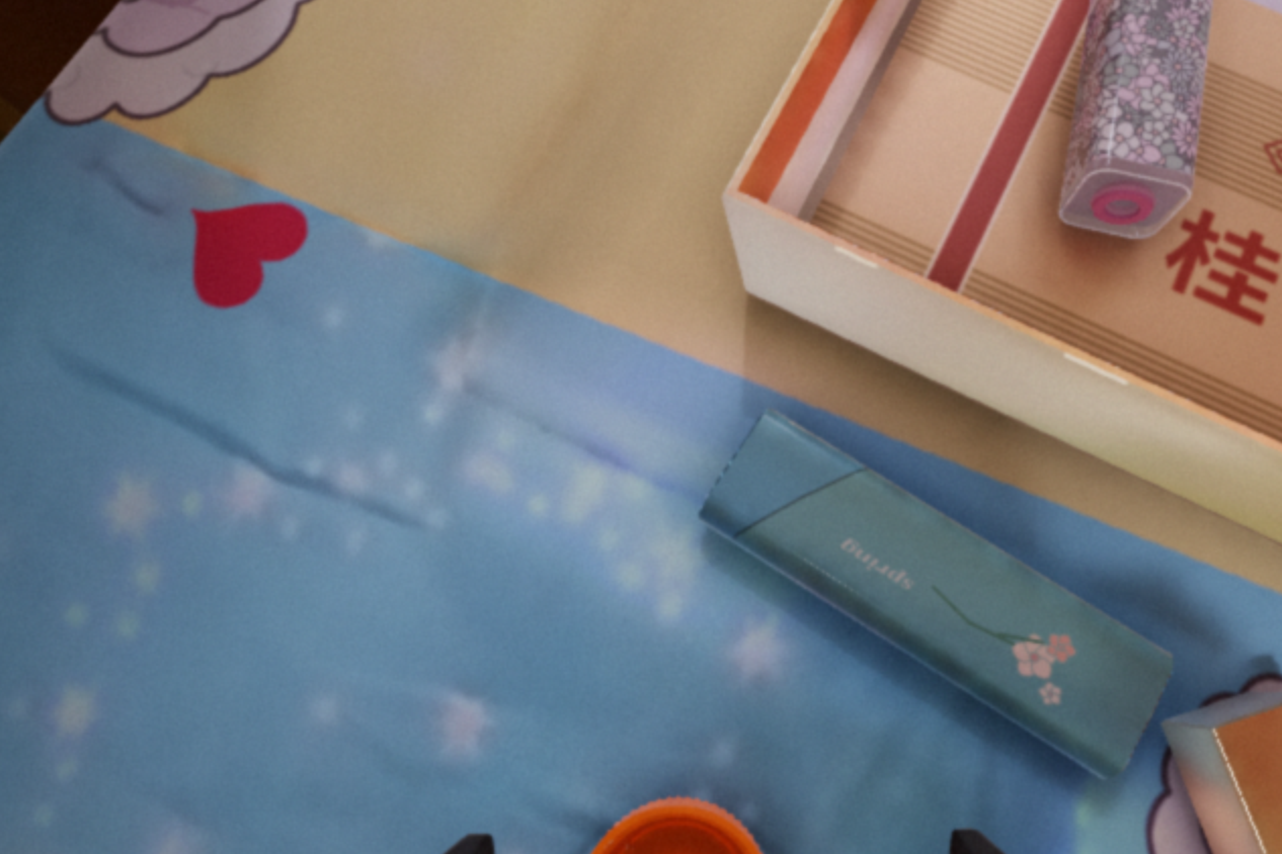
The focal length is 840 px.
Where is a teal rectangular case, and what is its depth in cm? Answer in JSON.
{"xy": [788, 498], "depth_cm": 14.5}
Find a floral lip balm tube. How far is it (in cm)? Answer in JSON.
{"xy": [1149, 59], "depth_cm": 15.5}
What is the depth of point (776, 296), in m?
0.160
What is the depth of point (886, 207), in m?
0.168
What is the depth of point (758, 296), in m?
0.164
